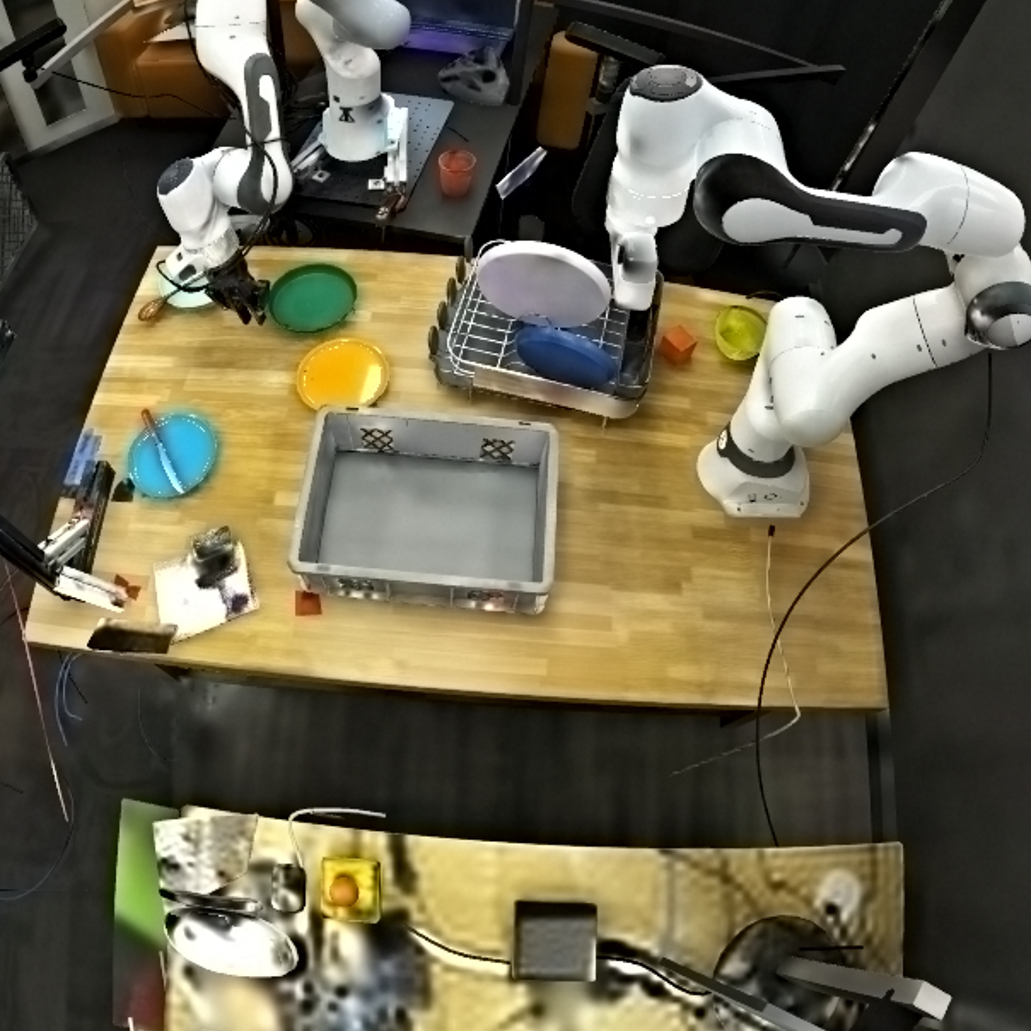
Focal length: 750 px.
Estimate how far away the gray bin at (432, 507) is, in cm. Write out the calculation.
Real size ≈ 39.9 cm
Edges: (298, 496), (556, 520)
Size in the image = √((556 - 298)² + (520 - 496)²) = 259 px
Depth = focal length × real size / size in the image = 750 × 39.9 / 259 = 115.5 cm
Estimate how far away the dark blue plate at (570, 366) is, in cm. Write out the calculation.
Real size ≈ 17.8 cm
Edges: (515, 340), (615, 374)
Size in the image = √((615 - 515)² + (374 - 340)²) = 106 px
Depth = focal length × real size / size in the image = 750 × 17.8 / 106 = 125.9 cm
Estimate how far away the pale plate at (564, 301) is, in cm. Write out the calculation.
Real size ≈ 23.9 cm
Edges: (478, 262), (607, 306)
Size in the image = √((607 - 478)² + (306 - 262)²) = 136 px
Depth = focal length × real size / size in the image = 750 × 23.9 / 136 = 131.8 cm
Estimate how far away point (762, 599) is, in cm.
127.4
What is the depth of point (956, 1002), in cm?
101.1
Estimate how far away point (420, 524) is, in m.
1.235
